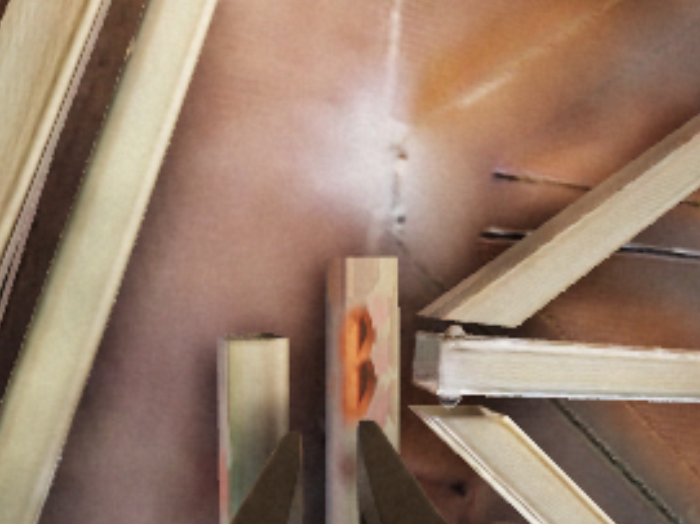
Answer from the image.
Could you figure out which of the spot at (579, 391) and the long beige bar at (78, 277) is farther away? Answer in a sentence.
The spot at (579, 391) is farther.
I need to know which is nearer the camera, the spot at (486, 311) or the spot at (40, 125). Tell me briefly.
The spot at (40, 125), it seems.
Find the depth of the spot at (476, 432). In inches, please. Tell me briefly.
Around 5.3 inches.
Can you tell how far the spot at (693, 130) is from the camera? In inches, please. Tell me briefly.
Estimated at 6.4 inches.
From the camera, how far is the spot at (688, 354)? In inches, please. Tell me briefly.
6.2 inches, roughly.
how far the long beige bar at (78, 277) from the spot at (11, 483)
In inches, please. Tell me briefly.
Straight line: 1.4 inches.
Camera-to-spot at (11, 483) range? In inches, please. Tell me briefly.
Roughly 4.0 inches from the viewpoint.
How much is the distance from the spot at (476, 432) to the spot at (693, 130)? In inches, please. Tell me briefly.
~3.8 inches
